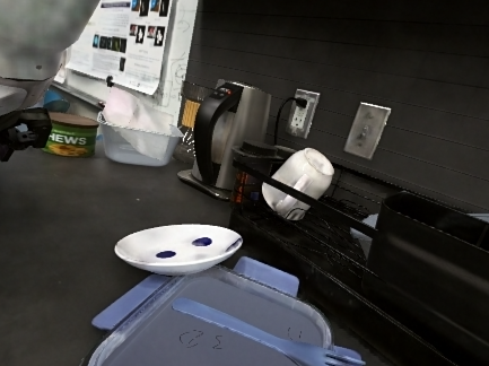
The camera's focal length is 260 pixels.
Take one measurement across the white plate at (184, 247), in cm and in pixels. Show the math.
True span ~ 12.7 cm
Edge pixels: (115, 250), (237, 250)
Span in pixels = 237 - 115 = 122 px
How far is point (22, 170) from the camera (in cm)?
44.5
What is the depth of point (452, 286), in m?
0.209
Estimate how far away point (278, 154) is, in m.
0.543
